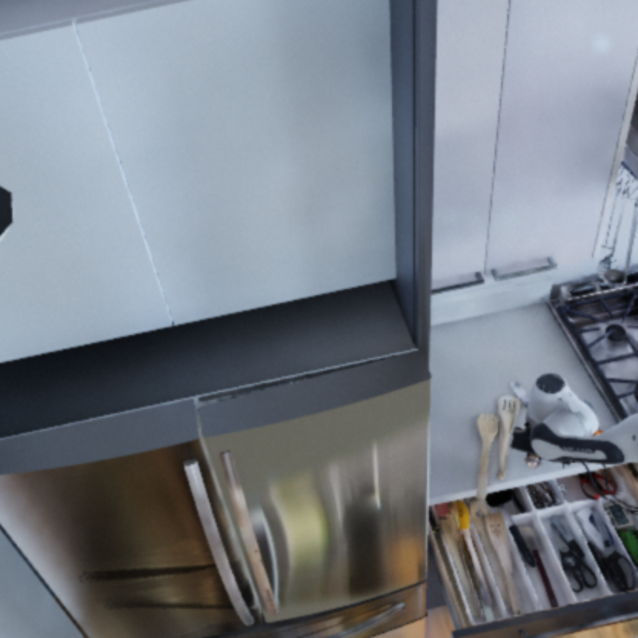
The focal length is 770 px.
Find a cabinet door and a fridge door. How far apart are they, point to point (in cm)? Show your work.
Cabinet door: pixel (586, 65), depth ≈ 166.1 cm
Fridge door: pixel (354, 486), depth ≈ 164.2 cm
Difference in the image plane ≈ 104.0 cm
Depth difference = 166.1 − 164.2 = 1.9 cm
Straight-line distance = √(difference in the image plane² + depth difference²) = √(104.0² + 1.9²) = 104.0 cm
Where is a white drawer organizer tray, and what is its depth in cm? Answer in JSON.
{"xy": [571, 508], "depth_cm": 224.7}
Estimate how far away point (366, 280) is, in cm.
157.7
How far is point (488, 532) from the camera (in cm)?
220.5
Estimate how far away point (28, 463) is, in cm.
145.1
